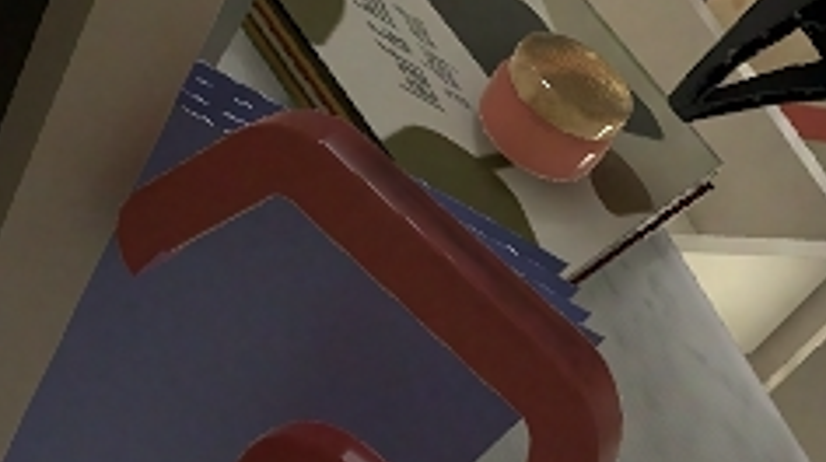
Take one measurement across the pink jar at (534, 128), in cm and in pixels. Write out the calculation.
Physical size ≈ 5.6 cm
Edge pixels: (483, 88), (588, 171)
Size in pixels = √((588 − 483)² + (171 − 88)²) = 134 px
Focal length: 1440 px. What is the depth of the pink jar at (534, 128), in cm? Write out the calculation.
Depth = focal length × physical size / size in pixels = 1440 × 5.6 / 134 = 60.2 cm
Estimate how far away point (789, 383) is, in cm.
199.5
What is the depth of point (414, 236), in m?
0.243
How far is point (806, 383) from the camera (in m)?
2.017
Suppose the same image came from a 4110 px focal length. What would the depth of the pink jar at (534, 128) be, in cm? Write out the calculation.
Depth = focal length × physical size / size in pixels = 4110 × 5.6 / 134 = 171.8 cm
